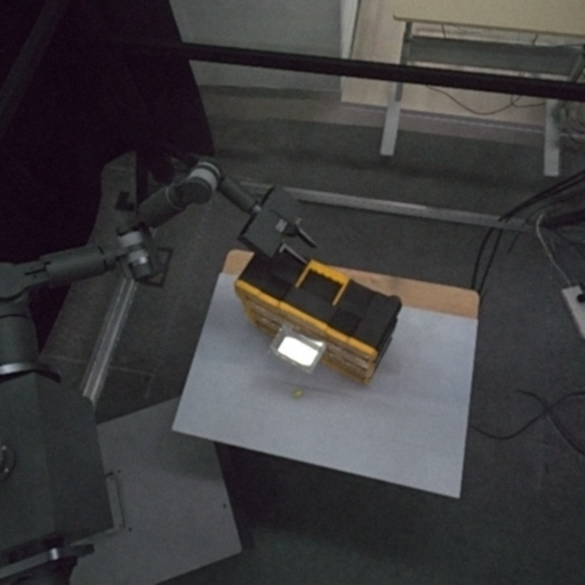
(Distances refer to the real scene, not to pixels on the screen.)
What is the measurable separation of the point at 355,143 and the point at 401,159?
241mm

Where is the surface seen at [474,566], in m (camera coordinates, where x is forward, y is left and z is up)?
(1.850, -0.642, -0.964)

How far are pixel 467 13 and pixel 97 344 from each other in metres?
1.968

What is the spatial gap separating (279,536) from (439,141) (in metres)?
1.916

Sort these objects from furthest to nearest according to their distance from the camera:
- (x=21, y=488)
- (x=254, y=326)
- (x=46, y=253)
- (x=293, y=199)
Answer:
(x=46, y=253) → (x=254, y=326) → (x=293, y=199) → (x=21, y=488)

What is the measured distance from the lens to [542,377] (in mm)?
2085

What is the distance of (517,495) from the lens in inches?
75.89

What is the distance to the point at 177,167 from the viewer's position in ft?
8.639

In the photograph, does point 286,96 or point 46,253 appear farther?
point 286,96

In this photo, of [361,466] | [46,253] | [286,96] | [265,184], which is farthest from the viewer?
[286,96]

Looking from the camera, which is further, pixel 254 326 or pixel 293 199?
pixel 254 326

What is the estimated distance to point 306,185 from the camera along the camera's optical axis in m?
2.528

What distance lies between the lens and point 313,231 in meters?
2.428

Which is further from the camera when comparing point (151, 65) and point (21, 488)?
point (151, 65)

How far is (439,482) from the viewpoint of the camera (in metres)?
1.381

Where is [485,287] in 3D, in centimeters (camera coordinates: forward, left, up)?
(225.3, -82.6, 2.2)

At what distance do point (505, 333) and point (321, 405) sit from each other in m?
1.060

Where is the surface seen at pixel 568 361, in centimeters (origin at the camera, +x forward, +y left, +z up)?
(210.2, -110.4, -27.7)

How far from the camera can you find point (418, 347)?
152.7cm

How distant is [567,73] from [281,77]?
1309mm

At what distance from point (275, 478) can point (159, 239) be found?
1.208 meters

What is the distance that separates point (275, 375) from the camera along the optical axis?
5.017 ft

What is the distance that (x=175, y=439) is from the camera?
1787mm
